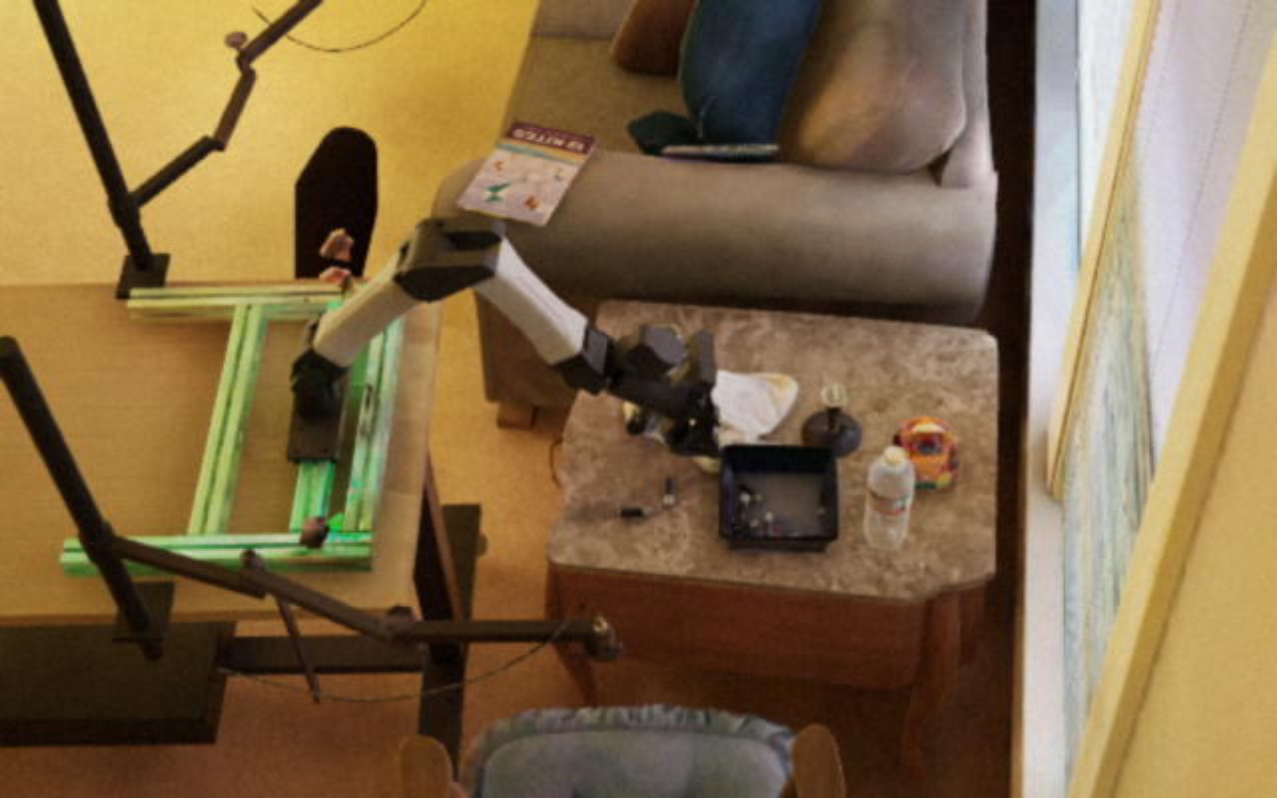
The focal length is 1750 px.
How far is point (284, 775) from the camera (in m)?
2.980
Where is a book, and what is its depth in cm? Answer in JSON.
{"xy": [513, 174], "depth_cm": 287.1}
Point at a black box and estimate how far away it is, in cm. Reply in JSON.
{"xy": [785, 469], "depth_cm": 262.0}
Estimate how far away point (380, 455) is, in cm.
243.6
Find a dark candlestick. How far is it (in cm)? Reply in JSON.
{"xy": [845, 439], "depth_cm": 265.5}
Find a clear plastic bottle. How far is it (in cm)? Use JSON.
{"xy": [880, 513], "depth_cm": 246.1}
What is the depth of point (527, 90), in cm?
341.3
